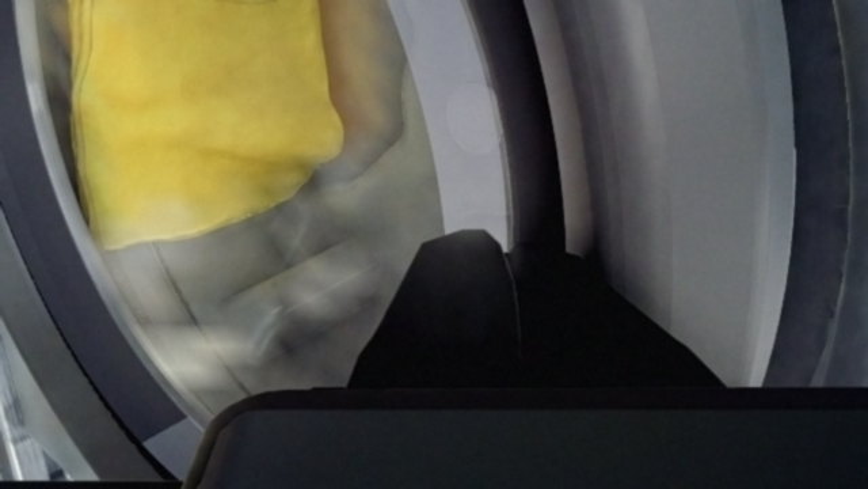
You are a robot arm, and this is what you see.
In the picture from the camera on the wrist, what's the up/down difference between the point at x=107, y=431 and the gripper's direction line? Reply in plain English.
A correction of 10.7 cm down.
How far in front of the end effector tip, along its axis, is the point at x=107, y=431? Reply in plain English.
7.9 cm along the approach axis.
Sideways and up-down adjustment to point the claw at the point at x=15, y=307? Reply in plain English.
Slide 14.2 cm to the left and 7.9 cm down.
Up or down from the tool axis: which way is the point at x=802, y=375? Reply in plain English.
For pointing at the point at x=802, y=375, the required vertical shift in gripper coordinates is down.
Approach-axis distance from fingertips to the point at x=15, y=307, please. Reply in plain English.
10.5 cm from the fingertips.
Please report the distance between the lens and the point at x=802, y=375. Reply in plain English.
It's roughly 11.8 cm from the lens.
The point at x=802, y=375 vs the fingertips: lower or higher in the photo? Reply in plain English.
In the photo, the point at x=802, y=375 appears lower than the fingertips.
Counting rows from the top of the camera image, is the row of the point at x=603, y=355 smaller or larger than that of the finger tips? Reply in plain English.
The row number is larger for the point at x=603, y=355.
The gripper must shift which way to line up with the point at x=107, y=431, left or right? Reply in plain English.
left
